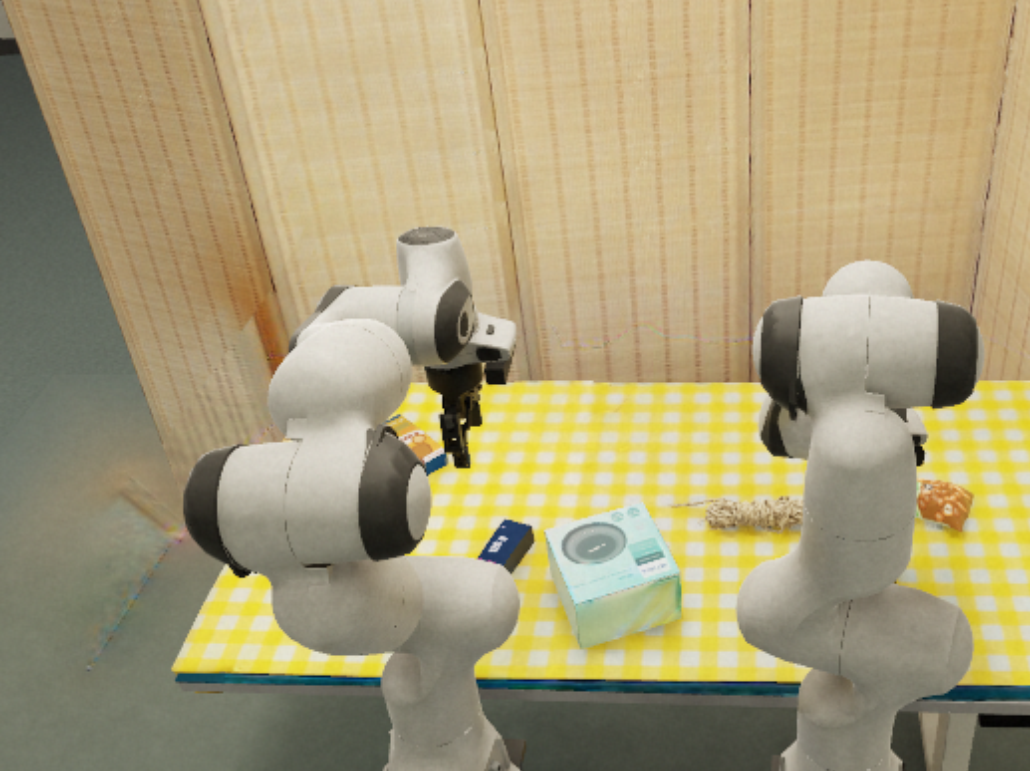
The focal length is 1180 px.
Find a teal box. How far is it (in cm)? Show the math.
Location: (628, 562)
Opposite edges: (597, 514), (634, 633)
Size in pixels = √((634 - 597)² + (633 - 514)²) = 125 px
Actual size ≈ 18.8 cm
Depth = focal length × actual size / size in pixels = 1180 × 18.8 / 125 = 177.5 cm
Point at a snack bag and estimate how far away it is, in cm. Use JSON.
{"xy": [939, 495], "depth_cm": 186.8}
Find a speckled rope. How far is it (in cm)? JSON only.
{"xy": [793, 513], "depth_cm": 187.5}
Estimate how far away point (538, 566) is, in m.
1.862
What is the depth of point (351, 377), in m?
1.075
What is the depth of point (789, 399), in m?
1.126
